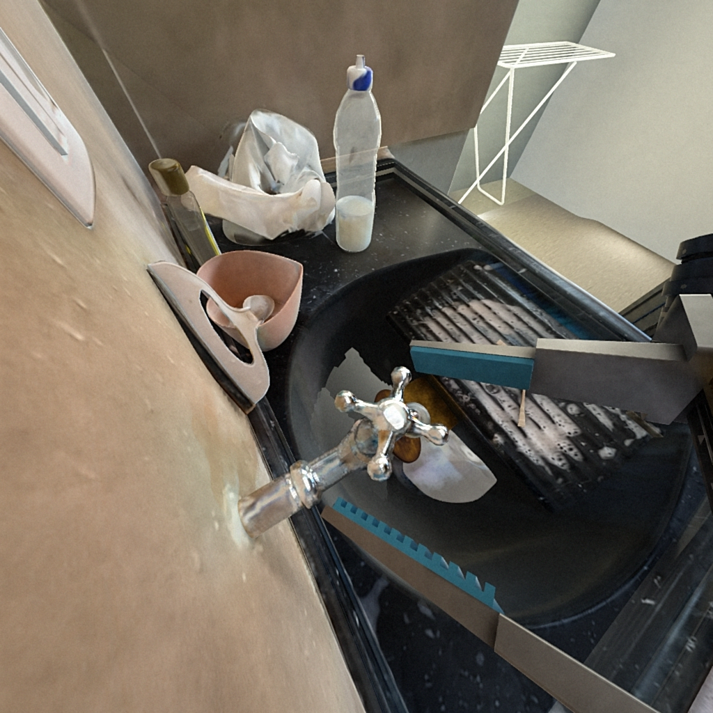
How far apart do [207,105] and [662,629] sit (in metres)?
0.822

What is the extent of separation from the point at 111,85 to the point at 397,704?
73.5 cm

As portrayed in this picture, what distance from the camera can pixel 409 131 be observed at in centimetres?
60.3

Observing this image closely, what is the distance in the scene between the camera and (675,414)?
8.2 cm

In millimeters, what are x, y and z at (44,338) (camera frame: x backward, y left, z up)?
(-66, 84, 5)

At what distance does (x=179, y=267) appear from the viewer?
19.8 cm

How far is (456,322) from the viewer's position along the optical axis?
1.457ft

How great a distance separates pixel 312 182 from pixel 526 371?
1.280ft

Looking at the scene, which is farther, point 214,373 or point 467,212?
point 467,212

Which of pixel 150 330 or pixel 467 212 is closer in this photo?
pixel 150 330

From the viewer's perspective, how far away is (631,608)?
0.211 meters

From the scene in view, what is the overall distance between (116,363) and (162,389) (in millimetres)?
27

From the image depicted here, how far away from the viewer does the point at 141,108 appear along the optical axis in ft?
1.204

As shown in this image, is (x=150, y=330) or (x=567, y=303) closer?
(x=150, y=330)

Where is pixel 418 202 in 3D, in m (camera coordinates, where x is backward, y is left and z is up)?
(-0.534, -0.135, 0.333)

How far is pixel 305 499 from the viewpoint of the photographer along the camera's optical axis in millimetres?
130

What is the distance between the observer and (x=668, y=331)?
8.1cm
